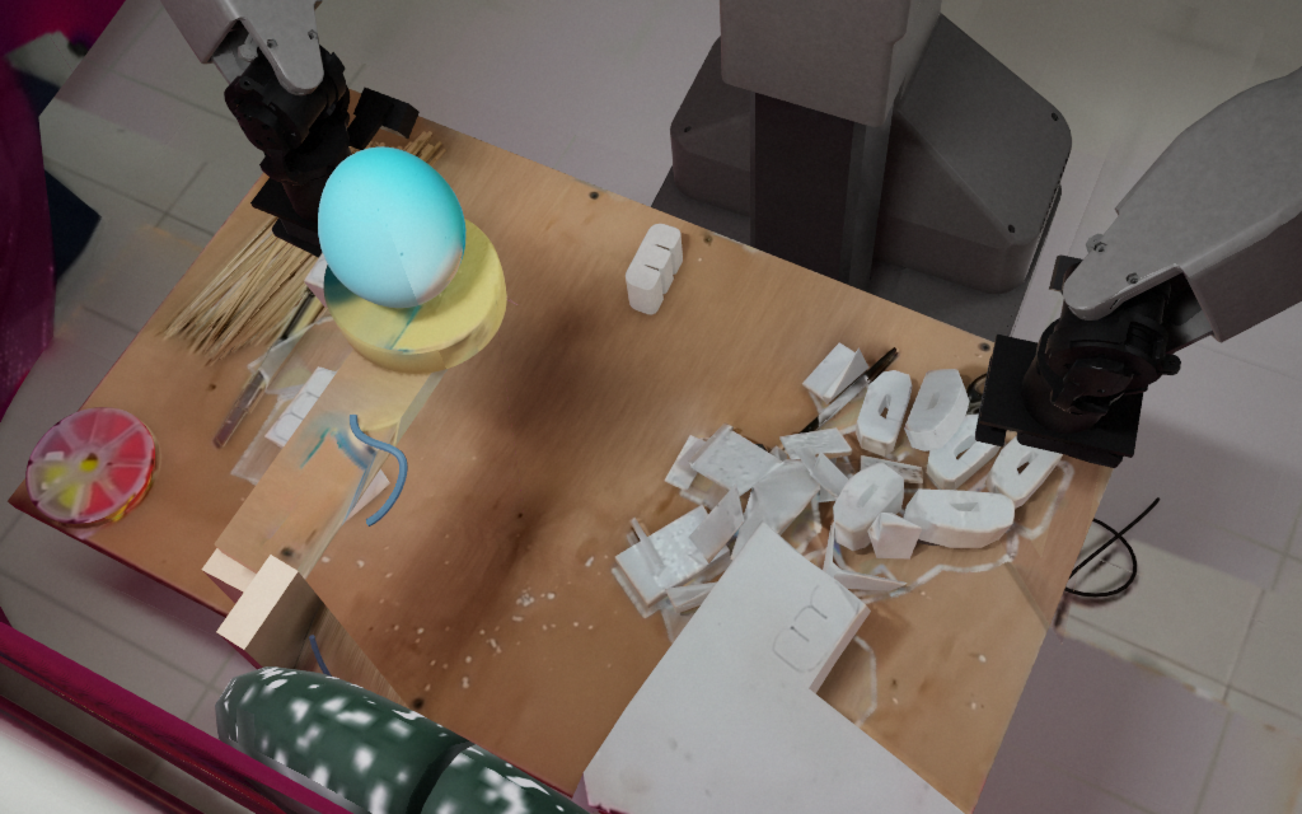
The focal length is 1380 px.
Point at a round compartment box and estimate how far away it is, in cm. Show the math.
Position in the image: (69, 475)
Opposite edges: (27, 465), (154, 465)
Apparent size = 154 − 27 = 127 px
True size ≈ 11.4 cm
Distance = focal length × true size ÷ apparent size = 1380 × 11.4 ÷ 127 = 123.9 cm
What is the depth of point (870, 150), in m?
1.421
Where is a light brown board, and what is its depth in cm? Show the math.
Position in the image: (321, 452)
Opposite edges: (253, 571), (392, 371)
Apparent size = √((392 − 253)² + (571 − 371)²) = 244 px
True size ≈ 14.4 cm
Distance = focal length × true size ÷ apparent size = 1380 × 14.4 ÷ 244 = 81.4 cm
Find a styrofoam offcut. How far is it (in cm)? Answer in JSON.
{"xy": [830, 490], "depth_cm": 111.7}
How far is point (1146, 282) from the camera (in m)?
0.768
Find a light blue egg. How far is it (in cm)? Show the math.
Position in the image: (398, 211)
Opposite edges: (333, 171), (447, 285)
Apparent size = √((447 − 333)² + (285 − 171)²) = 161 px
True size ≈ 8.7 cm
Distance = focal length × true size ÷ apparent size = 1380 × 8.7 ÷ 161 = 74.6 cm
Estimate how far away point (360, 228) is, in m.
0.727
